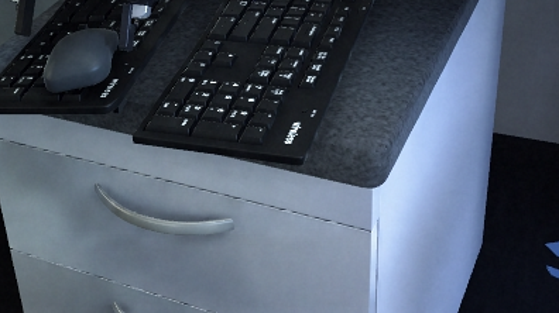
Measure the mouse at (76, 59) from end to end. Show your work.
Physical span ≈ 5.1 cm
Opposite edges: (51, 52), (110, 69)
Span in the image = √((110 - 51)² + (69 - 52)²) = 61 px
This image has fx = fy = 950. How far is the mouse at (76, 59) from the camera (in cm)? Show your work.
Depth = focal length · physical span / span in the image = 950 · 5.1 / 61 = 79.4 cm
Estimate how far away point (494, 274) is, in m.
1.352
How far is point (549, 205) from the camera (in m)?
1.471
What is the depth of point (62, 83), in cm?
76.3
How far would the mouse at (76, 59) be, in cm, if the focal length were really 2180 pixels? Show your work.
Depth = focal length · physical span / span in the image = 2180 · 5.1 / 61 = 182.3 cm
